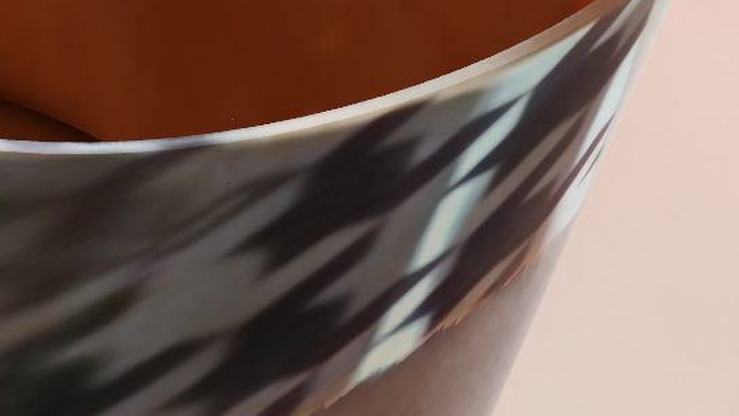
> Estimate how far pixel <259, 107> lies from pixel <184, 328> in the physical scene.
About 12.0 centimeters
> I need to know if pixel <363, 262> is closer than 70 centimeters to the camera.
Yes
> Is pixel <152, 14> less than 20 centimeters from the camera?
No
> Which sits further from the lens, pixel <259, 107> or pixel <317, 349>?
Pixel <259, 107>
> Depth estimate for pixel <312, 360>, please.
About 39.1 centimeters
